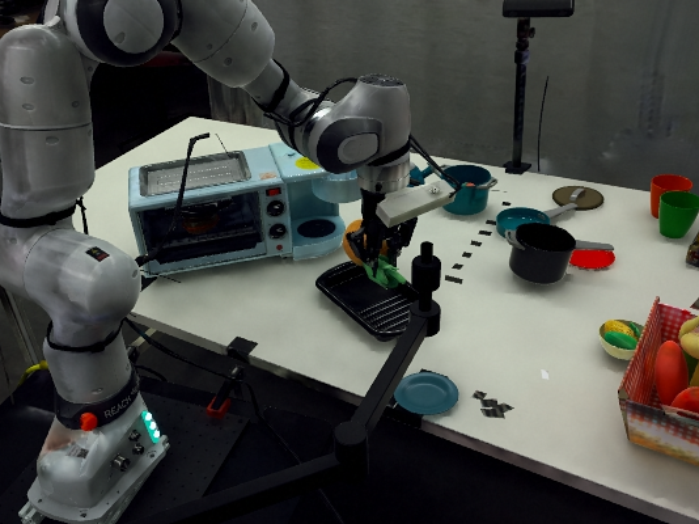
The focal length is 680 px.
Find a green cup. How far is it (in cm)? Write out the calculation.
Pixel: (673, 207)
Endpoints: (680, 191), (680, 238)
Size in pixels = 238 - 191 = 47 px
Real size ≈ 10.1 cm
Distance = focal length * real size / size in pixels = 680 * 10.1 / 47 = 146.1 cm
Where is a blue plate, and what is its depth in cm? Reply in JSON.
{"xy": [441, 396], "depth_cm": 111.5}
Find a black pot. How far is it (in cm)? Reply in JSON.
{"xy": [554, 249], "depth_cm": 137.9}
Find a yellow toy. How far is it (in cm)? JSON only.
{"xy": [690, 334], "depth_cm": 101.0}
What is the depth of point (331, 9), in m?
2.118
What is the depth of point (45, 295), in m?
0.854
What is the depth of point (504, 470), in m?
1.920
